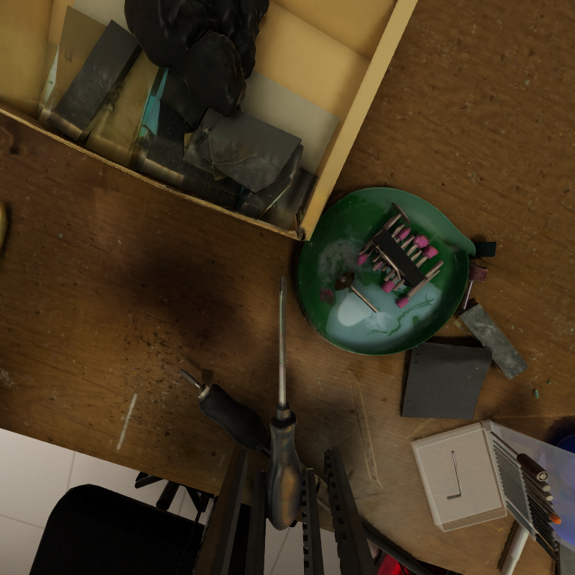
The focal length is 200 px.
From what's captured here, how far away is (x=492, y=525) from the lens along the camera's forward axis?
0.652 ft

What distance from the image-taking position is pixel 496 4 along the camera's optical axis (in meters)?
0.136

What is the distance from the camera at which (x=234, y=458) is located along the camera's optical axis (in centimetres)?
9.8

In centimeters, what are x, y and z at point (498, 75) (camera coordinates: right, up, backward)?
(14.8, 14.9, -14.2)

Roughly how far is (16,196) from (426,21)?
0.322m

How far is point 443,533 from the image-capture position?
0.657ft

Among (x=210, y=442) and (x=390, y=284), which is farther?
(x=210, y=442)

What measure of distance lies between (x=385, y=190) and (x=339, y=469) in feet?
0.549

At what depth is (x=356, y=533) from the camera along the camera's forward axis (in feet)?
0.235

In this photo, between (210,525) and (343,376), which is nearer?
(210,525)

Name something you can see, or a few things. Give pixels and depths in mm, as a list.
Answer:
- bit case [529, 466]: 148 mm
- screwdriver [287, 502]: 107 mm
- dark grey square sheet [454, 385]: 169 mm

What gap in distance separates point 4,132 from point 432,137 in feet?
1.029

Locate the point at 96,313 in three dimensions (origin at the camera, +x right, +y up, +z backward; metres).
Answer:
(-0.159, -0.021, -0.168)

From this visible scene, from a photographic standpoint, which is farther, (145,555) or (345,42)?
(145,555)

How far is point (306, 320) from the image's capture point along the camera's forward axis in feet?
0.514

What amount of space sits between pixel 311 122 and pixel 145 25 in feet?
0.334

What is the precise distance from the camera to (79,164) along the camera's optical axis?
15.2 cm

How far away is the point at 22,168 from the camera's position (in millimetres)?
152
